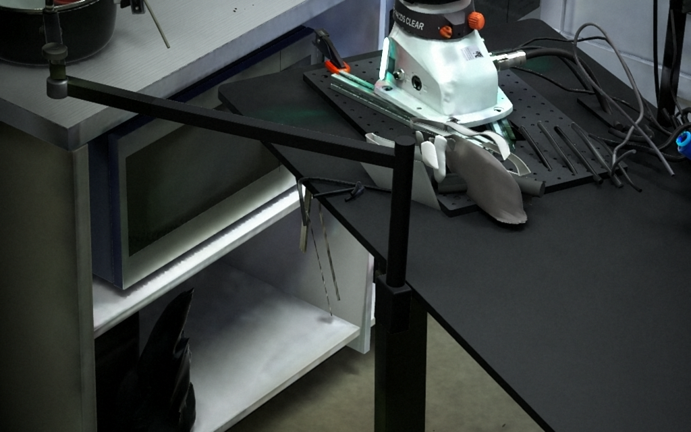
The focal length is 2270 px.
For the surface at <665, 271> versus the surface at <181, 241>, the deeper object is the surface at <181, 241>.
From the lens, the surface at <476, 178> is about 10.5 ft away.
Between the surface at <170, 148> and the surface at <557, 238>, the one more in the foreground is the surface at <557, 238>.
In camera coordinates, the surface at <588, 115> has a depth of 11.5 ft.
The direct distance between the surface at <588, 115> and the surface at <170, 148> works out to 2.4 ft.
